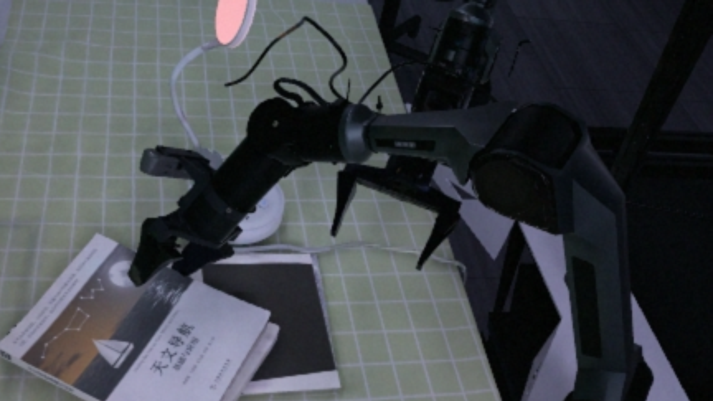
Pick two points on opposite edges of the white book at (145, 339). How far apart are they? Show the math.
Real size ≈ 24.3 cm
Edge pixels: (48, 288), (232, 384)
Size in the image = √((232 − 48)² + (384 − 288)²) = 208 px
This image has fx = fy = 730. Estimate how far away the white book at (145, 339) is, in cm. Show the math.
Depth = focal length × real size ÷ size in the image = 730 × 24.3 ÷ 208 = 85.3 cm
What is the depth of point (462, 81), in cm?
89.1
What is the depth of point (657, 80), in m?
0.775
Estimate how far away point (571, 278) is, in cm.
64.4
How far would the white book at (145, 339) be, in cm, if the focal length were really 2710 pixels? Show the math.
Depth = focal length × real size ÷ size in the image = 2710 × 24.3 ÷ 208 = 316.6 cm
